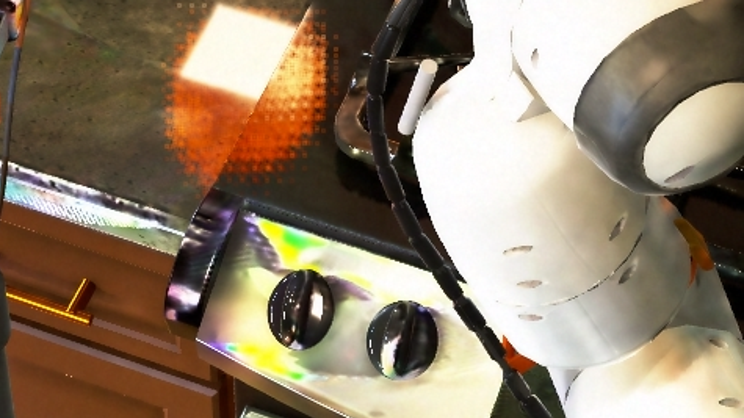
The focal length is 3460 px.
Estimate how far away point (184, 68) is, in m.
2.490
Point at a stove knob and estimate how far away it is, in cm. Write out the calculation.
Position in the image: (411, 334)
Edge pixels: (402, 300), (402, 380)
Apparent size = 380 - 300 = 80 px
True size ≈ 5.6 cm
Depth = focal length · true size / apparent size = 3460 · 5.6 / 80 = 242.2 cm
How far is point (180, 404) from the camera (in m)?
2.627
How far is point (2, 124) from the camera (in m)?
2.465
